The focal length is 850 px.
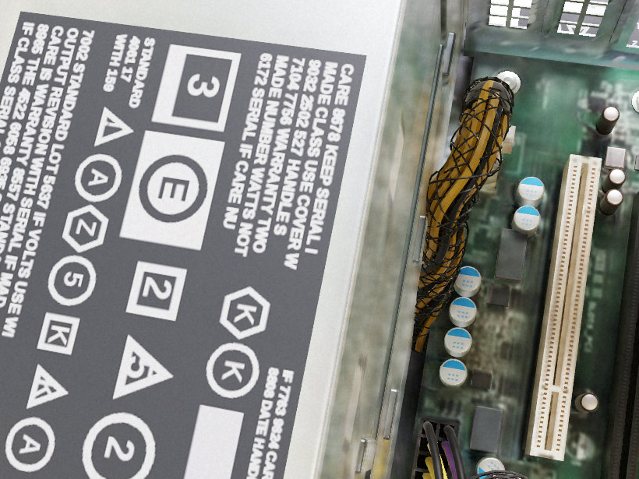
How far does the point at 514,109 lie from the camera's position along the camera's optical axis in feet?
0.861

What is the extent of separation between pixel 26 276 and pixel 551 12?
0.180m

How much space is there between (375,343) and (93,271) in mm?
54

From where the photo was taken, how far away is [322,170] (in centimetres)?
10.9

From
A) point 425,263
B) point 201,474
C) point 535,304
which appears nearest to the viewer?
point 201,474

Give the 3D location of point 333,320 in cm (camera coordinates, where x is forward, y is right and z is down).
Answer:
(10.5, 0.2, 1.0)

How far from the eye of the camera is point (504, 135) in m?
0.204

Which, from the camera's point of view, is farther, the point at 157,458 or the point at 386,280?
the point at 386,280

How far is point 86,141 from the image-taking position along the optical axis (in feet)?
0.376

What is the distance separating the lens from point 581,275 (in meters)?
0.233

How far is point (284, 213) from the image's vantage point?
108mm

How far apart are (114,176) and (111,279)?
14 millimetres

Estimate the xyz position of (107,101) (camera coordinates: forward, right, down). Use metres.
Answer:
(0.115, -0.028, -0.019)

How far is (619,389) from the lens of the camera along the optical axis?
229 millimetres

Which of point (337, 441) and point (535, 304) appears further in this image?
point (535, 304)

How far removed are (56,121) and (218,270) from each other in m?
0.031

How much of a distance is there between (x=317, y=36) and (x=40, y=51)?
3.8cm

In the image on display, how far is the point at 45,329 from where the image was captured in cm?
10.9

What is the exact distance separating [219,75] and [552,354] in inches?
5.84

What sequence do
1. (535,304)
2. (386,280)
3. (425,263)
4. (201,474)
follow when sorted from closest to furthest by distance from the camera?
(201,474) < (386,280) < (425,263) < (535,304)

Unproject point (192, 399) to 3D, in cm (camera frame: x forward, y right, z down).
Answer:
(10.5, -1.5, 2.0)

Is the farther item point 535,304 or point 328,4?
point 535,304

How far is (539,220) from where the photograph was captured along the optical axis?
24.4cm
